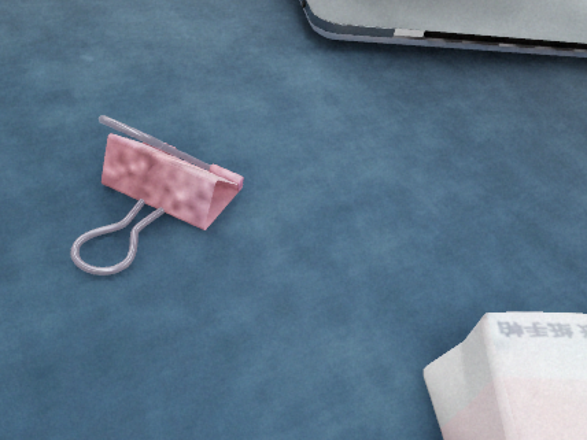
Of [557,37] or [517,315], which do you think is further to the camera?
[557,37]

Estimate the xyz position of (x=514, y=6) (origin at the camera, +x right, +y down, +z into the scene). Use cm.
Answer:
(10.5, -10.2, 25.4)

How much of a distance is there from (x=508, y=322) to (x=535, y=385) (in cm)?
1.3

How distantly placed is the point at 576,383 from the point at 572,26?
0.21 m

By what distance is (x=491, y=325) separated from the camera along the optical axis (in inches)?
4.01

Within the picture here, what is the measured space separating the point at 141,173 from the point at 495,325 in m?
0.09

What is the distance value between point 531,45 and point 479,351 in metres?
0.19

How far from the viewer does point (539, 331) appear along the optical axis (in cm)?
10.2

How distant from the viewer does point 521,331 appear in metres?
0.10

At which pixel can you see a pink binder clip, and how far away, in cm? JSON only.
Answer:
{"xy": [163, 174], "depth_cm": 13.7}

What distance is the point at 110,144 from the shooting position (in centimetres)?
13.9

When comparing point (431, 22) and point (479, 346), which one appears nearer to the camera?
point (479, 346)

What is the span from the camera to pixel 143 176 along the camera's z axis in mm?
139

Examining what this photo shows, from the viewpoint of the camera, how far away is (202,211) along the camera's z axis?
136mm

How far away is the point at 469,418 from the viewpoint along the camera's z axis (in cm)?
10.0

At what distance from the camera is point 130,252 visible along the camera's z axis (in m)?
0.13

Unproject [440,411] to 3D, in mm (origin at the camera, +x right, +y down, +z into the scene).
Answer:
(31, 40, 110)

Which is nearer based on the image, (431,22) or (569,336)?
(569,336)
